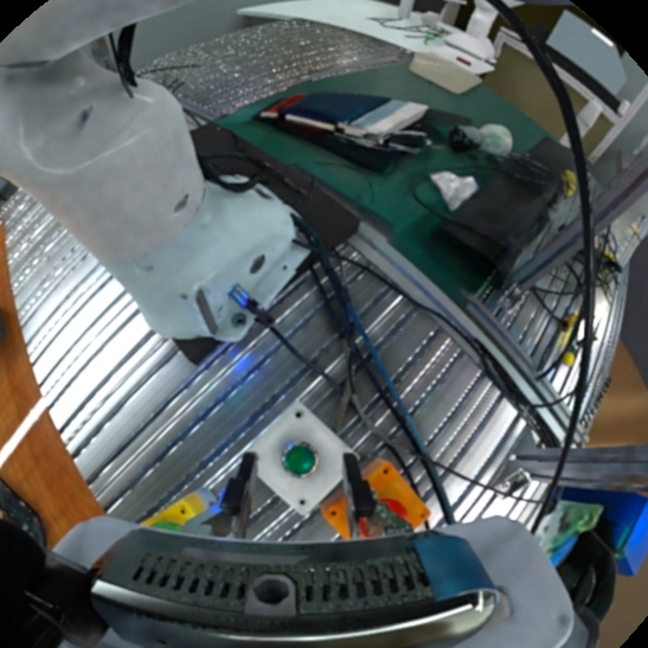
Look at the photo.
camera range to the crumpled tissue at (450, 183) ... 0.467 meters.
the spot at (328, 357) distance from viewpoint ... 0.325 meters.
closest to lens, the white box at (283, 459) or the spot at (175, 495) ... The white box at (283, 459).
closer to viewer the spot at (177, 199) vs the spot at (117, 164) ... The spot at (117, 164).
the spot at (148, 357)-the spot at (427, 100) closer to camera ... The spot at (148, 357).
